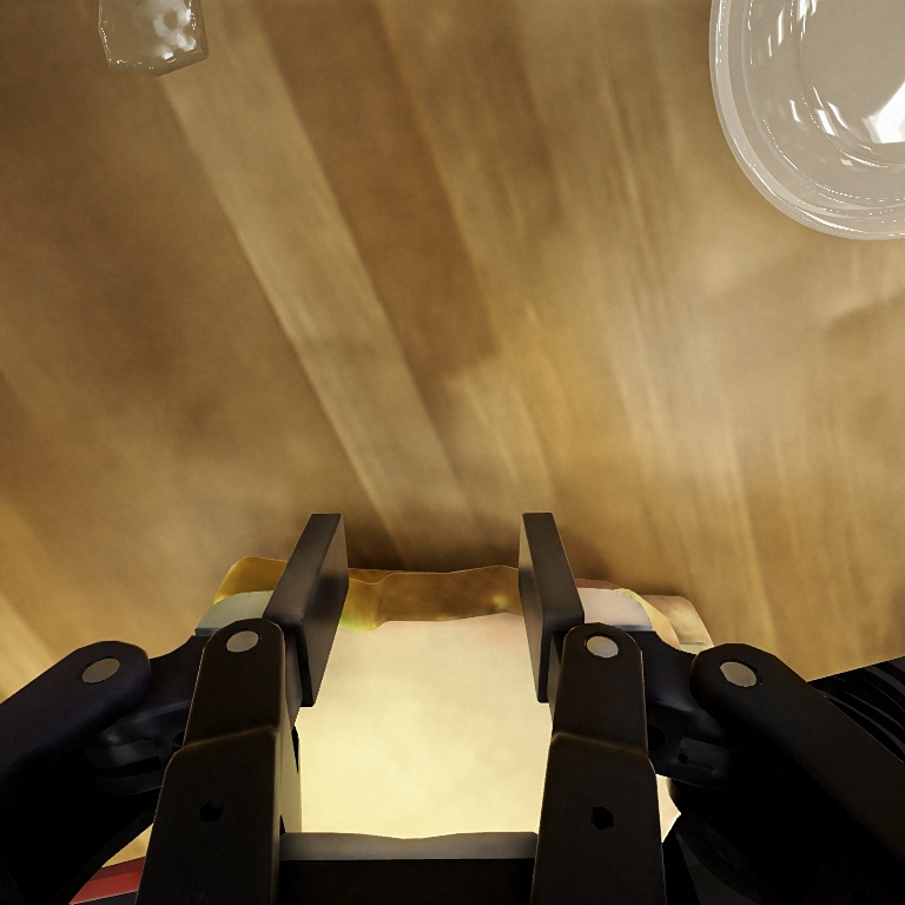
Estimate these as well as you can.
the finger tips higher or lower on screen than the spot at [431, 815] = higher
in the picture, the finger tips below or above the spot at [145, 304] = below
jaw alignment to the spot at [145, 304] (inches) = 3.1 left and 2.1 up
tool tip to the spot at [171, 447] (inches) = 3.5
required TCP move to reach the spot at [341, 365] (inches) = 1.0 left, 1.4 up and 1.5 forward
